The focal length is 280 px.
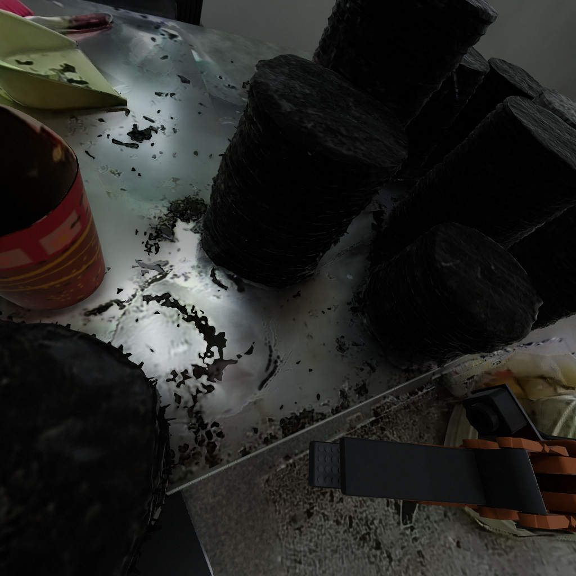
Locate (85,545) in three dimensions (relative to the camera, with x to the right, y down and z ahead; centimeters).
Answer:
(-11.5, 14.6, 16.0)

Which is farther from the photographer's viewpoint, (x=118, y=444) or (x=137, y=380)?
(x=137, y=380)

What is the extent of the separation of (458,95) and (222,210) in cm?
61.6

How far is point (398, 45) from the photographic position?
0.344 m

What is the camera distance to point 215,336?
0.429 m

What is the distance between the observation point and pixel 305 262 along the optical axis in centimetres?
45.1

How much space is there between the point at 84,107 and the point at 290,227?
1.745 ft

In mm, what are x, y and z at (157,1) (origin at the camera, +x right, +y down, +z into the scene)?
(-384, -840, 826)

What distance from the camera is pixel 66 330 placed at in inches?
8.24

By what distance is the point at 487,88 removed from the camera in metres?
0.683

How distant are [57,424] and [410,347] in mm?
464

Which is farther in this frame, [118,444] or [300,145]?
[300,145]

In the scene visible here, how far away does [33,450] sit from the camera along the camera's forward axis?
170 millimetres

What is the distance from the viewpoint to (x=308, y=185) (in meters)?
0.323

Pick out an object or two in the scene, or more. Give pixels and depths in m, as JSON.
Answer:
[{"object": "green dustpan", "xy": [31, 60], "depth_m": 0.584}]

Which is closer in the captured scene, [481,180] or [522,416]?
[522,416]

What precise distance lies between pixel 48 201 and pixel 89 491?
366mm

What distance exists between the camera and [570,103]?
23.24 inches
